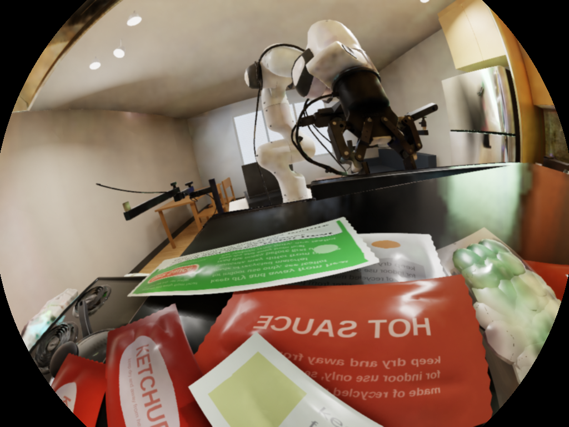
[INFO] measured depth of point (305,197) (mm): 834
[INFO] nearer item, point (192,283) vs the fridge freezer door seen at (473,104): point (192,283)
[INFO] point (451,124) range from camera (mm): 1279
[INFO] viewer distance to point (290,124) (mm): 734
